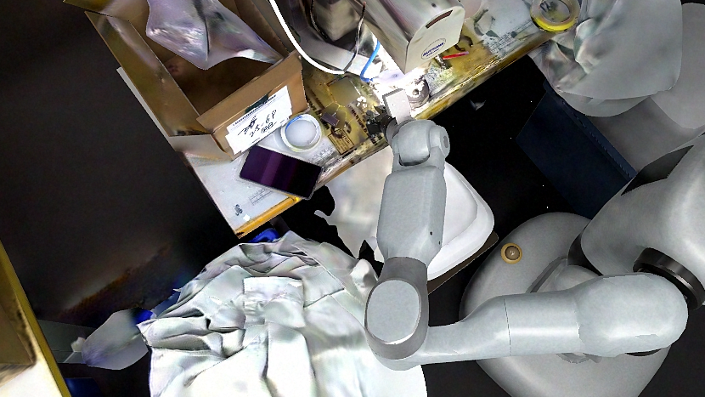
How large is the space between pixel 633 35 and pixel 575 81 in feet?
0.612

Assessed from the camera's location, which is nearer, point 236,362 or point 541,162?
point 236,362

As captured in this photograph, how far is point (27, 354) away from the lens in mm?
1250

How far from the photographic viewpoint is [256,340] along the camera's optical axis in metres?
1.311

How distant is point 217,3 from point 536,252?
1.127 metres

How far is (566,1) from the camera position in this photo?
144.3cm

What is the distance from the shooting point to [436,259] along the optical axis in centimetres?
143.5

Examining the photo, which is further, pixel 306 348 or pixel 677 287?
pixel 306 348

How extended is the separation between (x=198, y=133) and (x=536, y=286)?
1.058 metres

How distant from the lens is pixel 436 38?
1.107 meters

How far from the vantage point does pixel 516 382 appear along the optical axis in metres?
1.692

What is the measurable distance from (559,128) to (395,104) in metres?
0.898

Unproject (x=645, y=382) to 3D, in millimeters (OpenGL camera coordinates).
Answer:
(823, -517, -1689)

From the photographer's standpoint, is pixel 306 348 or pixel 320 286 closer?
pixel 306 348

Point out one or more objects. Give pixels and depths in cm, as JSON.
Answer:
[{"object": "black smartphone", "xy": [295, 183], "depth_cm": 133.4}, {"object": "plastic bag", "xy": [188, 31], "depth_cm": 117.0}, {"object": "tape roll", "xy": [301, 148], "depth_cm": 134.8}]

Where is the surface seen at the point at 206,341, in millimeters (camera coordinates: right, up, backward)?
(-312, -306, -1312)

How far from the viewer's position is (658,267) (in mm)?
836

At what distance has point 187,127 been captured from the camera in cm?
113.9
